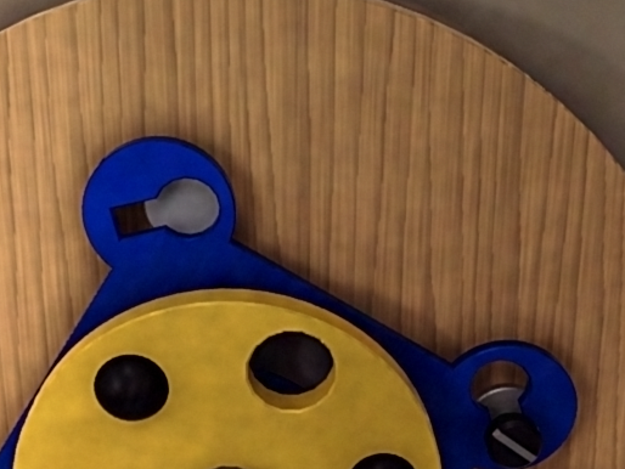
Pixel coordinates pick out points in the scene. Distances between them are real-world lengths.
Going straight from the spot at (579,456) to the spot at (272,160) covers 8 cm.
Looking at the spot at (48,450) and the spot at (607,142), the one further back is the spot at (607,142).
The depth of the spot at (167,345) is 17 cm.
The distance from the camera to the spot at (579,456) comes out to 19 cm.
From the spot at (48,450) to the spot at (607,142) it is 12 cm.
The spot at (43,250) lies at roughly 18 cm from the camera.
As the crow flies, the spot at (43,250) to the spot at (49,0) is 5 cm.
